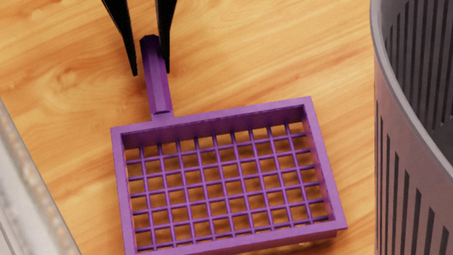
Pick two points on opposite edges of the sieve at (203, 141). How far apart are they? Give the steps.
Real size ~ 14.1 cm
Edge pixels: (113, 157), (318, 123)
Apparent size = sqrt((318 - 113)**2 + (157 - 123)**2) = 208 px
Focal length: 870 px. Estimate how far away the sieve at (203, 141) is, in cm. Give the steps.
Depth = focal length * real size / apparent size = 870 * 14.1 / 208 = 59.0 cm
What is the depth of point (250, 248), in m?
0.563
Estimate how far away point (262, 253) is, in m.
0.571
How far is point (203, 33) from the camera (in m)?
0.685
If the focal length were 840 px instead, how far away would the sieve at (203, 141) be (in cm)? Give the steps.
Depth = focal length * real size / apparent size = 840 * 14.1 / 208 = 56.9 cm
